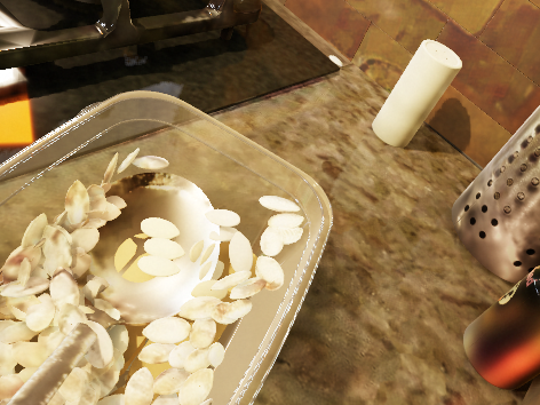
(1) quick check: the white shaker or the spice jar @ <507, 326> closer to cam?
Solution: spice jar
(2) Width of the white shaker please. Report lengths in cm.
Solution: 3.7
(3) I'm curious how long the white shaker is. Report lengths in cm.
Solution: 9.4
